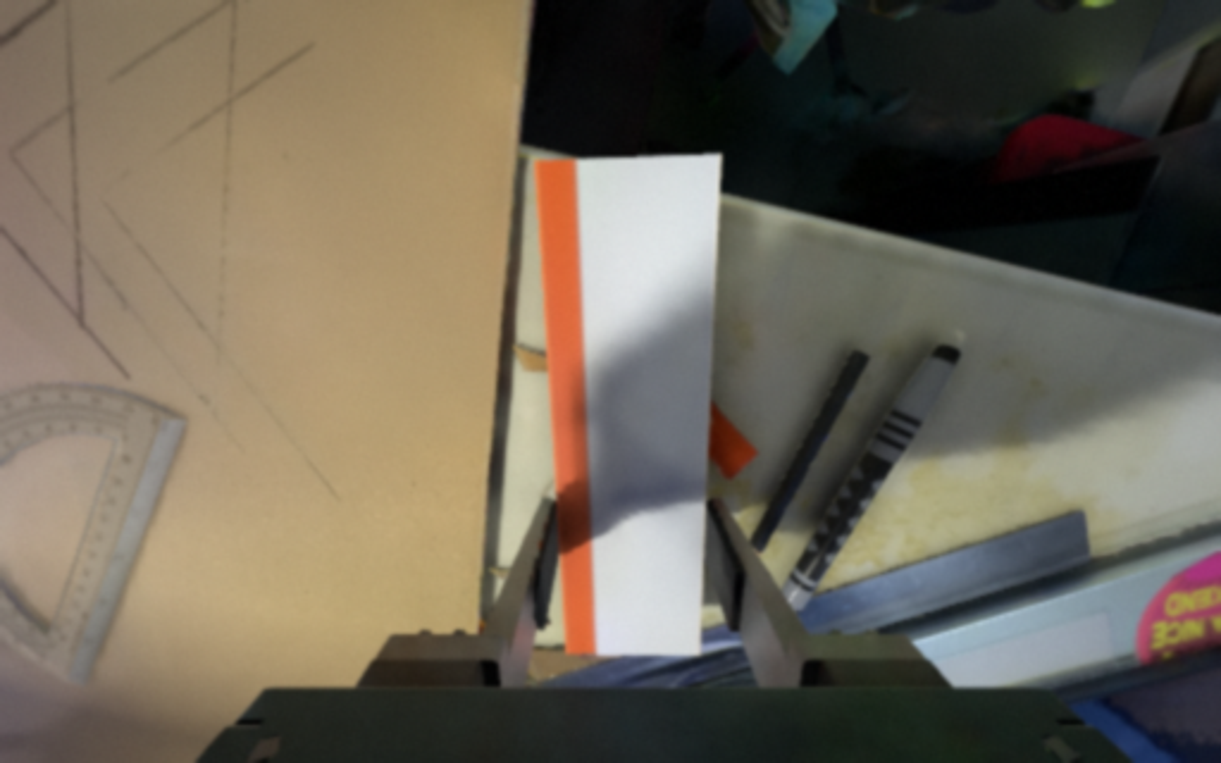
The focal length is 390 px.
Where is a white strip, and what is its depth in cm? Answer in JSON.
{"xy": [630, 392], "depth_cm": 14.0}
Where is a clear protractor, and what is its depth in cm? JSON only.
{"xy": [108, 568], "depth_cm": 16.9}
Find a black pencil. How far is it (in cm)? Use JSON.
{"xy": [831, 413], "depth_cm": 15.9}
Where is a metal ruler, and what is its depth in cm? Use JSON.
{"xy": [905, 599], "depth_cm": 18.5}
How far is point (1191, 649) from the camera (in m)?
0.179
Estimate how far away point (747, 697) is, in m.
0.071
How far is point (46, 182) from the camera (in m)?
0.137
